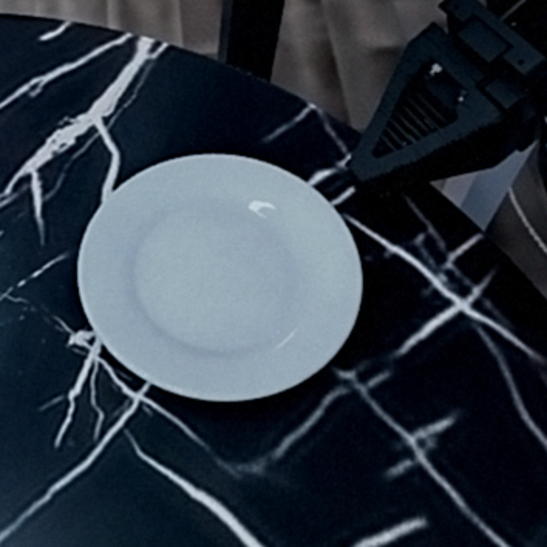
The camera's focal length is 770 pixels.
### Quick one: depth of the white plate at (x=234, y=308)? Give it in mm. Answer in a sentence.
The depth is 420 mm.

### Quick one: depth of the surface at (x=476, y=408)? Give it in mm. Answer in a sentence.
The depth is 415 mm.

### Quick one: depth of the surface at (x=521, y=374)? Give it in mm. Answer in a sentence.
The depth is 428 mm.

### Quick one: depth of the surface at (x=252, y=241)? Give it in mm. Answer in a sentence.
The depth is 443 mm.

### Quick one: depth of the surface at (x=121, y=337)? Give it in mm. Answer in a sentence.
The depth is 392 mm.

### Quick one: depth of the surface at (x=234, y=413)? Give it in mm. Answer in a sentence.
The depth is 395 mm.

